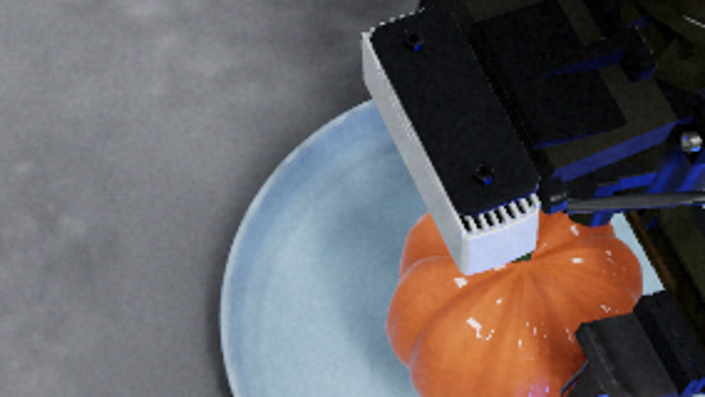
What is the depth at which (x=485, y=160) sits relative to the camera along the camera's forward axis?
0.52 meters

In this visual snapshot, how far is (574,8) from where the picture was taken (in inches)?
21.54

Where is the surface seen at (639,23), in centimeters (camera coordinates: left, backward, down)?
(-7.4, -54.0, -4.5)

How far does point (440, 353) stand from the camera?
62.8cm

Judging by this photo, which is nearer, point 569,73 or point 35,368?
point 569,73

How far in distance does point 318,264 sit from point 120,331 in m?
0.07

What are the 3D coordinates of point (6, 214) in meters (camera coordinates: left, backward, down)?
(0.127, -0.755, 0.006)

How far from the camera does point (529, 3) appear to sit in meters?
0.55

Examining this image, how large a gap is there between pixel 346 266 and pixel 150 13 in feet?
0.45

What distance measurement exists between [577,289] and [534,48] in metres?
0.12

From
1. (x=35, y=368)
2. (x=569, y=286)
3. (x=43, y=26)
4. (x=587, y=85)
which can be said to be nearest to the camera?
(x=587, y=85)

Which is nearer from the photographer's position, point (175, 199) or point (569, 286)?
point (569, 286)

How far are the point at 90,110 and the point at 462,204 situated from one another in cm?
30.0

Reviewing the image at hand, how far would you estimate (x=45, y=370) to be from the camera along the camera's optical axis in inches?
28.43

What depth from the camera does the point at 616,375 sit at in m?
0.57

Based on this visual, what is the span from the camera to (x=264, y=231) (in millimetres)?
735

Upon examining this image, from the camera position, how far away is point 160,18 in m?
0.80

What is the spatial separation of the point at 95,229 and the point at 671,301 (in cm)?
25.3

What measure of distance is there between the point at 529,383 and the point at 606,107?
4.94 inches

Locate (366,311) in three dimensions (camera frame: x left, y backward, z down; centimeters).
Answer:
(-0.5, -73.4, 4.0)

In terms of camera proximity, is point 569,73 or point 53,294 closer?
point 569,73

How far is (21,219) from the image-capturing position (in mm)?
754

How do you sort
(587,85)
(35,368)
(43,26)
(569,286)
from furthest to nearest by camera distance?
(43,26) > (35,368) > (569,286) > (587,85)
